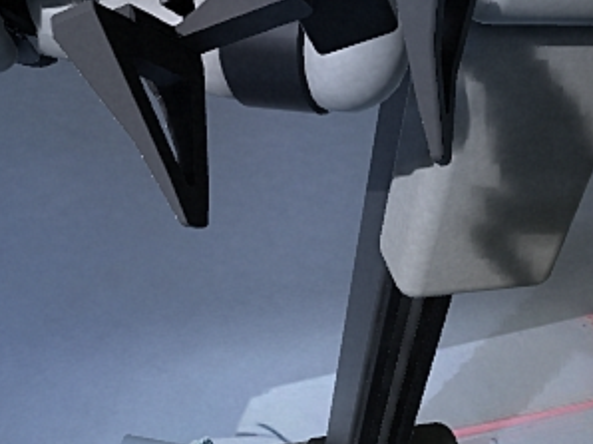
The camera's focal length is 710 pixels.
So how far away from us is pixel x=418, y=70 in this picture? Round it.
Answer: That's 22 cm.
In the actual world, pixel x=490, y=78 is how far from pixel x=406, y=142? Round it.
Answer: Close to 11 cm.
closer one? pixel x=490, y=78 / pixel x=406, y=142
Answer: Pixel x=490, y=78 is nearer the lens.
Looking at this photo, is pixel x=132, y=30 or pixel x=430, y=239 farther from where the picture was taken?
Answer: My answer is pixel x=430, y=239.
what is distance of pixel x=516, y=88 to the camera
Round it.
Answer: Roughly 56 cm.
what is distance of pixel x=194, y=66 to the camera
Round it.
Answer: Pixel x=194, y=66 sits about 29 cm away.
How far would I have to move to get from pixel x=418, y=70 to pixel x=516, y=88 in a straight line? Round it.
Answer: Around 38 cm.
